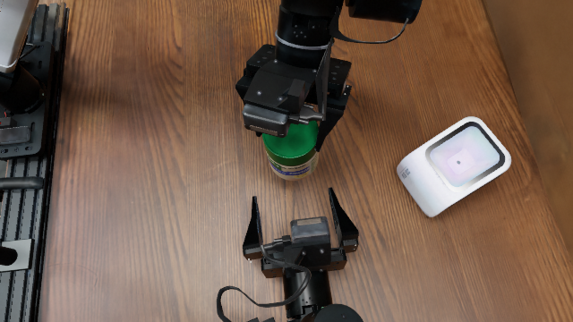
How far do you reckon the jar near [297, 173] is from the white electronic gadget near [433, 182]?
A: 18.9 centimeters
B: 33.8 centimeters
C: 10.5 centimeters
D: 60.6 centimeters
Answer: A: 18.9 centimeters
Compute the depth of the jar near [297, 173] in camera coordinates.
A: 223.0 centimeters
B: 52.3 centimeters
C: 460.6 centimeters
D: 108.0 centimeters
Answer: B: 52.3 centimeters
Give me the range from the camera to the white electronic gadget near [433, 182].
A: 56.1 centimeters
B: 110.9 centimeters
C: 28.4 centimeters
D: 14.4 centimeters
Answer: A: 56.1 centimeters
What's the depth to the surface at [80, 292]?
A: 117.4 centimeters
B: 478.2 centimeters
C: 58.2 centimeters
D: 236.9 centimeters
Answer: C: 58.2 centimeters
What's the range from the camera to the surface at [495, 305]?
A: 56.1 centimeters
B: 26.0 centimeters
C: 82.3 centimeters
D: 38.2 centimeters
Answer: A: 56.1 centimeters
